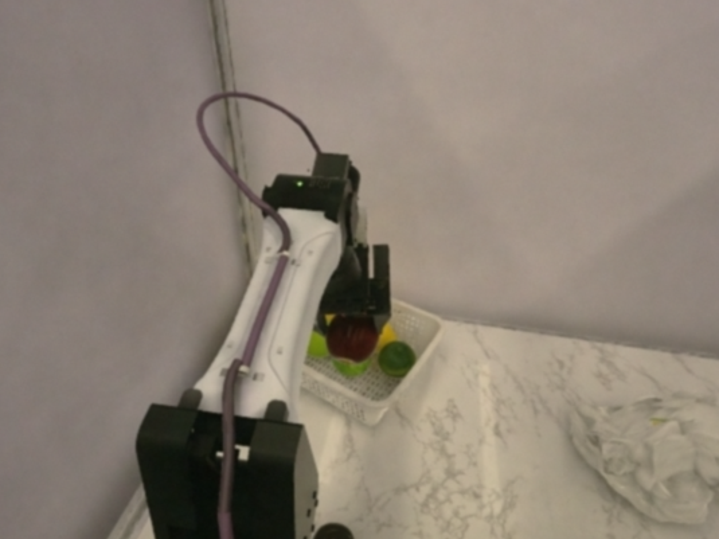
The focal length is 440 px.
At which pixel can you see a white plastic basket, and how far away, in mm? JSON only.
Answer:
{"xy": [366, 411], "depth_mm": 729}

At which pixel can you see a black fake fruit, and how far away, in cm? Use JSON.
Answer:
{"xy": [331, 536], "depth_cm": 57.2}

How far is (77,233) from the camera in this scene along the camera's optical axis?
52.1 centimetres

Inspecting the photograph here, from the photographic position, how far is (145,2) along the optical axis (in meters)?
0.583

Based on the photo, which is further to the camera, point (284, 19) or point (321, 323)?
point (284, 19)

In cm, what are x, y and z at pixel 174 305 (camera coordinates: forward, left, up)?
(74.9, 31.8, -6.2)

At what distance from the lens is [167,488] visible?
0.251 metres

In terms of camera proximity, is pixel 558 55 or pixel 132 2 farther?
pixel 558 55

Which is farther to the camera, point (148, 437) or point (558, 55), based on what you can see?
point (558, 55)

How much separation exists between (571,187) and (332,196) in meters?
0.601

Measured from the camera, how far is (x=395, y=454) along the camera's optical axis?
72.7 centimetres

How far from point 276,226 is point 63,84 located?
1.072ft

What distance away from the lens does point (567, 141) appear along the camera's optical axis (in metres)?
0.758

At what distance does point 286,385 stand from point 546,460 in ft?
2.071

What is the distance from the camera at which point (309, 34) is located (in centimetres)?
73.8

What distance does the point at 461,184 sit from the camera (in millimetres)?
839

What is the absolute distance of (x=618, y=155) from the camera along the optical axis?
2.475ft

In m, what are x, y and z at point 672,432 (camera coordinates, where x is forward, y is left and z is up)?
(0.621, -0.449, -0.233)

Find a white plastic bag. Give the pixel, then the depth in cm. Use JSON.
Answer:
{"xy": [692, 434], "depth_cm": 62.4}

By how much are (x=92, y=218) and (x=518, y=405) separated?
2.476 ft
